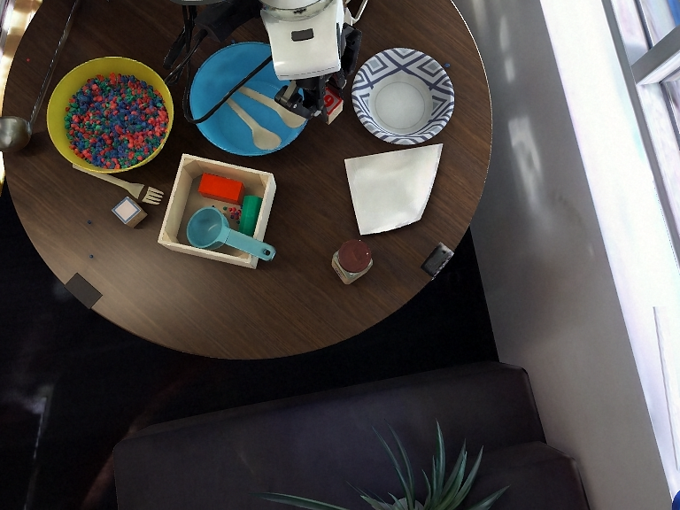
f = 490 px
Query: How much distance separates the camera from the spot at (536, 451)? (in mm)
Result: 1257 millimeters
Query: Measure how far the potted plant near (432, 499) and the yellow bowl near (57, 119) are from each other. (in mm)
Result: 1072 millimeters
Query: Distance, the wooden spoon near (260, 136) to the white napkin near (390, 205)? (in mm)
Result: 218 millimeters
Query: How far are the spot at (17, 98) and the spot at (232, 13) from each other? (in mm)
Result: 457 millimeters
